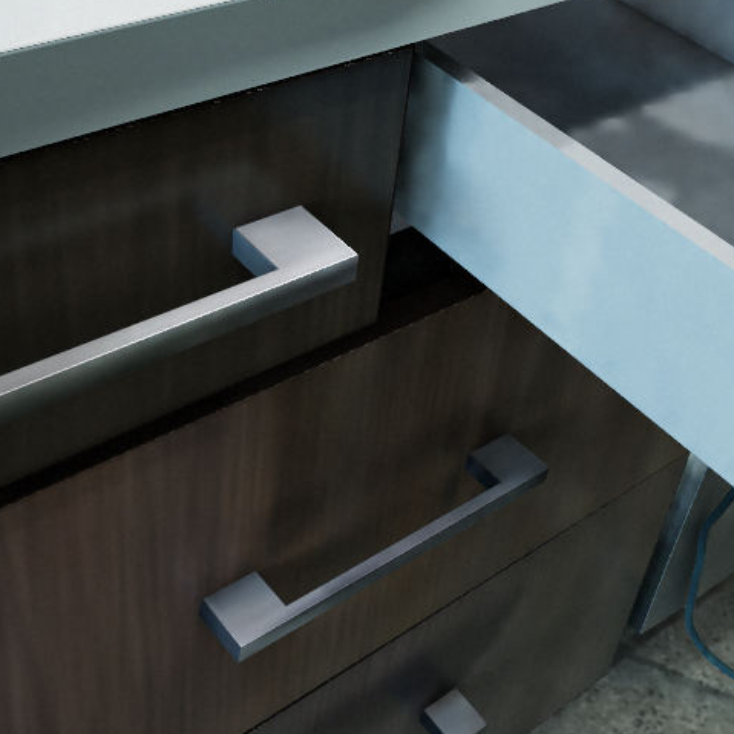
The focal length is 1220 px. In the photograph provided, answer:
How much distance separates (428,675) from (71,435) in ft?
1.525

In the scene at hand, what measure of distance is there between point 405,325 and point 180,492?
13.7 centimetres

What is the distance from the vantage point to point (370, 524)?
718 mm

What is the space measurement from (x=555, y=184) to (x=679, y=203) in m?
0.148

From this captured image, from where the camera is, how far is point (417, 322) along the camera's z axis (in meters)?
0.623

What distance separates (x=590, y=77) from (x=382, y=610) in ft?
1.190

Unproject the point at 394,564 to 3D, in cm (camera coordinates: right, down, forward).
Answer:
(1.6, 10.8, 68.4)

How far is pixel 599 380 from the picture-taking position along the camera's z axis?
0.798m

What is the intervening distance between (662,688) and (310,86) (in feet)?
3.085

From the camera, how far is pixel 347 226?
0.552 meters

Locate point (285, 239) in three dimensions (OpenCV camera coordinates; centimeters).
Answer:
(-3.3, -5.3, 50.3)

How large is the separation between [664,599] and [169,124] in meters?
0.845

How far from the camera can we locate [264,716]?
2.551 ft

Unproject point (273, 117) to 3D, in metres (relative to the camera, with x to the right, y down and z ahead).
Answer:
(-0.037, -0.100, 0.482)

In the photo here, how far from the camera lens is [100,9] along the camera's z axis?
1.324 feet

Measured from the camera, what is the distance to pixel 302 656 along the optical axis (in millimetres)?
763

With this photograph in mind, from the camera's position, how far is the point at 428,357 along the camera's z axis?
25.57 inches

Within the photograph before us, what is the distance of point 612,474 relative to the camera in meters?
0.905
